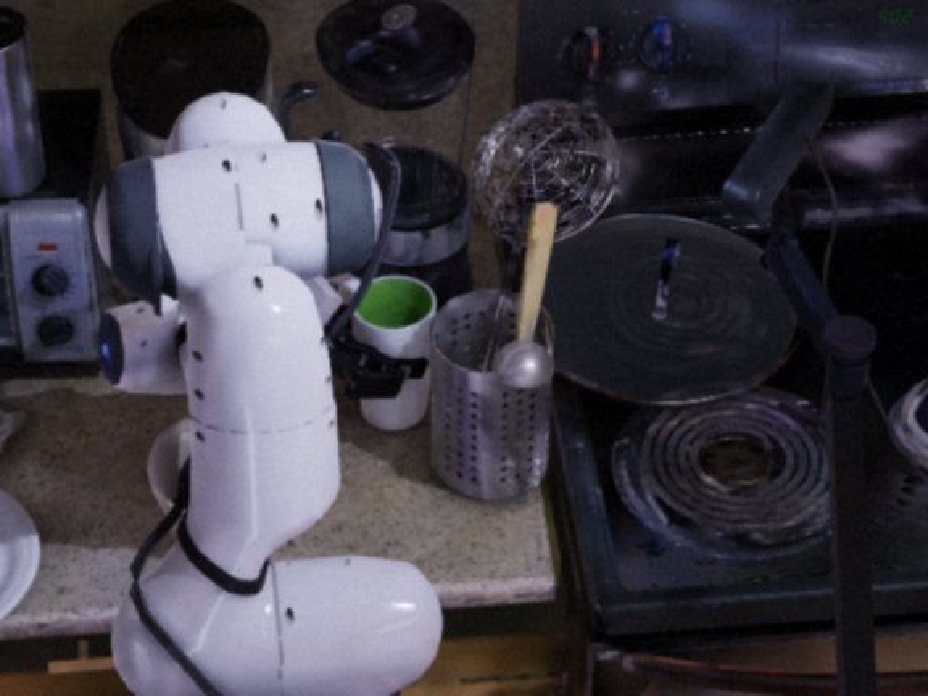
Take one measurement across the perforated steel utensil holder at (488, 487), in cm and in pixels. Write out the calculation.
True size ≈ 21.1 cm
Edges: (490, 290), (490, 502)
Size in pixels = 502 - 290 = 212 px
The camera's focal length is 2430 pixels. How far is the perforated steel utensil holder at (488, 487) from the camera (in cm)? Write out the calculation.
Distance from the camera = focal length × true size / size in pixels = 2430 × 21.1 / 212 = 241.9 cm
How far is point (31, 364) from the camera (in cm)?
255.2
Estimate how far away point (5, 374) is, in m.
2.583
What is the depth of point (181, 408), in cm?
253.4
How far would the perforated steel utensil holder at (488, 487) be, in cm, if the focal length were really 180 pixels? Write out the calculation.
Distance from the camera = focal length × true size / size in pixels = 180 × 21.1 / 212 = 17.9 cm
